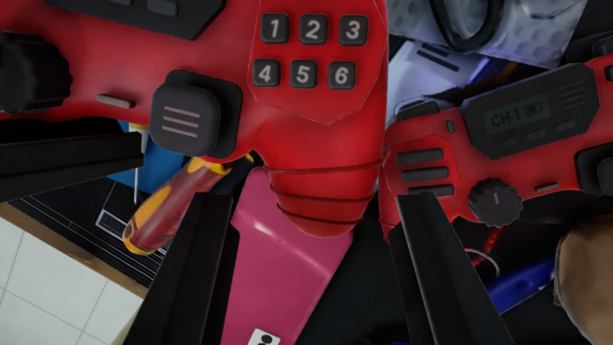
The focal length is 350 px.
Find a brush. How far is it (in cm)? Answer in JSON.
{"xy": [511, 288], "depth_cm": 23.2}
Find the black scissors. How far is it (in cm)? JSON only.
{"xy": [451, 35], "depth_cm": 17.8}
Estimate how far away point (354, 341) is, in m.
0.279
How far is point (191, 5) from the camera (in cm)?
8.8
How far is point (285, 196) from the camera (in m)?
0.121
